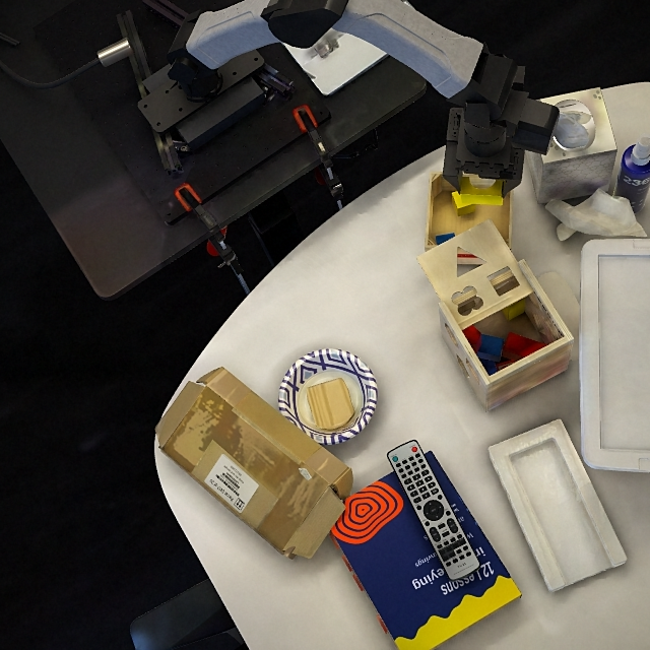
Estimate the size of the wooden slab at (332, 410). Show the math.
Real size: about 7.6 cm
Opposite edges: (323, 383), (339, 428)
Size in the image = sqrt((339 - 323)^2 + (428 - 383)^2) = 48 px
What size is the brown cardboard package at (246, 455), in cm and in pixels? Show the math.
Real size: about 30.9 cm
Opposite edges: (175, 400), (334, 525)
Size in the image = sqrt((334 - 175)^2 + (525 - 400)^2) = 202 px
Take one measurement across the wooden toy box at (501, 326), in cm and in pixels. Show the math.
Real size: about 25.1 cm
Opposite edges: (450, 238), (536, 385)
Size in the image = sqrt((536 - 450)^2 + (385 - 238)^2) = 170 px
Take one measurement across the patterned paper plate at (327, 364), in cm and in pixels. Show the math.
Real size: about 14.8 cm
Opposite edges: (293, 364), (367, 423)
Size in the image = sqrt((367 - 293)^2 + (423 - 364)^2) = 95 px
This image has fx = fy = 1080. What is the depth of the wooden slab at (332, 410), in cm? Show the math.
Distance = focal length * real size / size in the image = 1080 * 7.6 / 48 = 171.0 cm
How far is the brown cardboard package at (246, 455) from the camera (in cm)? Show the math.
Distance = focal length * real size / size in the image = 1080 * 30.9 / 202 = 165.2 cm
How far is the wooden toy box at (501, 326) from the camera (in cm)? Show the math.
Distance = focal length * real size / size in the image = 1080 * 25.1 / 170 = 159.5 cm
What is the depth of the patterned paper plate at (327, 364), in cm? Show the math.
Distance = focal length * real size / size in the image = 1080 * 14.8 / 95 = 168.3 cm
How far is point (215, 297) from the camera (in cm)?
257.2
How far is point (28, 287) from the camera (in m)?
2.650
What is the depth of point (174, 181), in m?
1.650
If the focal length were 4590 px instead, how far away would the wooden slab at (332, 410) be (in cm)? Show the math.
Distance = focal length * real size / size in the image = 4590 * 7.6 / 48 = 726.8 cm
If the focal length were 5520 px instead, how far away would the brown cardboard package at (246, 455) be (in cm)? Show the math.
Distance = focal length * real size / size in the image = 5520 * 30.9 / 202 = 844.4 cm
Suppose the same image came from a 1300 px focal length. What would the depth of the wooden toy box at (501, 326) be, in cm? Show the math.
Distance = focal length * real size / size in the image = 1300 * 25.1 / 170 = 191.9 cm
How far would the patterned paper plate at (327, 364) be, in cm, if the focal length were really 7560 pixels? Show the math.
Distance = focal length * real size / size in the image = 7560 * 14.8 / 95 = 1177.8 cm
